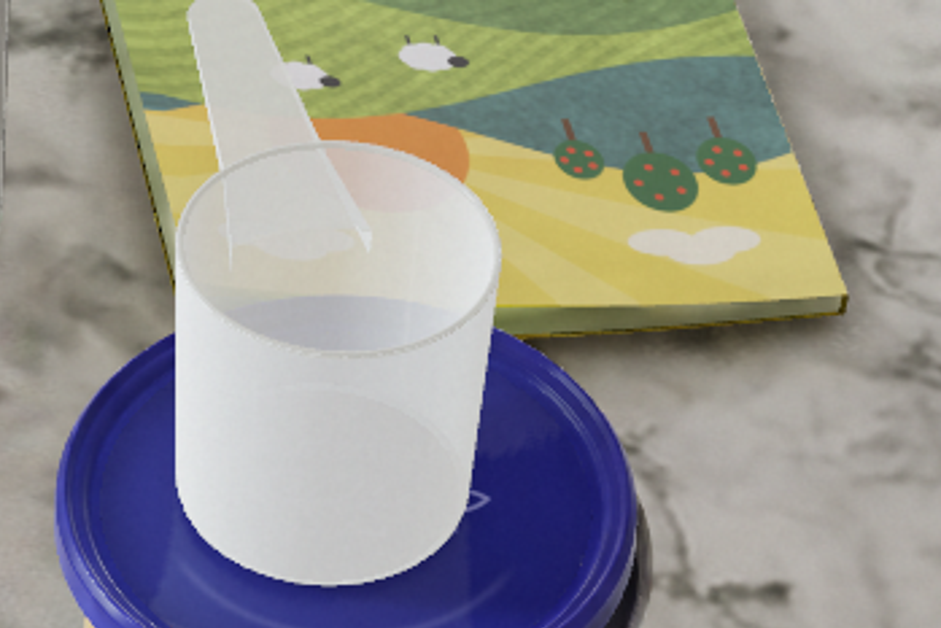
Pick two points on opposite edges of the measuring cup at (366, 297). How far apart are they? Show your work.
Actual span ≈ 4.5 cm
Endpoints: (175, 286), (495, 305)
Apparent span = √((495 − 175)² + (305 − 286)²) = 321 px
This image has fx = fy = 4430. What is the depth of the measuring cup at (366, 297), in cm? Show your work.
Depth = focal length × actual span ÷ apparent span = 4430 × 4.5 ÷ 321 = 62.1 cm
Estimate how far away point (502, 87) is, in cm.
89.4
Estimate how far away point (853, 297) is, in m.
0.88
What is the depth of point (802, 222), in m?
0.88
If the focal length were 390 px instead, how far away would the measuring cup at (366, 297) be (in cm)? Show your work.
Depth = focal length × actual span ÷ apparent span = 390 × 4.5 ÷ 321 = 5.5 cm
